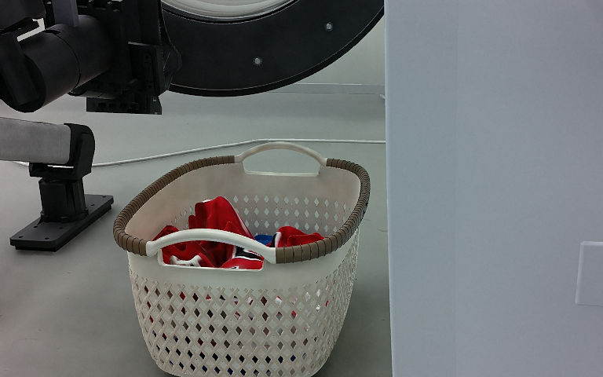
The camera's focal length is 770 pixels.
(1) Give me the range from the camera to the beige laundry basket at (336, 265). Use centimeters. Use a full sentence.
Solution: In camera coordinates, the beige laundry basket at (336, 265) has a depth of 71.2 cm.
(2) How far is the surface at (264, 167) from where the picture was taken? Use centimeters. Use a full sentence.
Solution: The surface at (264, 167) lies at roughly 143.5 cm from the camera.
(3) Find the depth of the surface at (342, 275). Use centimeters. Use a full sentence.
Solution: Along the camera's viewing axis, the surface at (342, 275) is 73.3 cm out.
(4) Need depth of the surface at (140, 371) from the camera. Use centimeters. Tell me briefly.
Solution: The depth at the surface at (140, 371) is 76.7 cm.
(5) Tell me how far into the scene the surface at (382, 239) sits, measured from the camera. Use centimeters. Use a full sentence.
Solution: The surface at (382, 239) has a depth from the camera of 108.2 cm.
